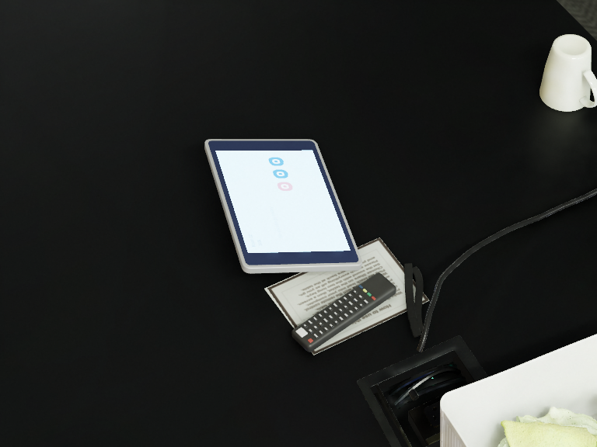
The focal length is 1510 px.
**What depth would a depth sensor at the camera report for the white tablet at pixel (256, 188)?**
2.25m

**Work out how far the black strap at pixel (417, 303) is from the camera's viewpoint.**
2.17m

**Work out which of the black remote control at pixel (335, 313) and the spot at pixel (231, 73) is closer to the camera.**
the black remote control at pixel (335, 313)

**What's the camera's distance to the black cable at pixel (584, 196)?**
2.29m

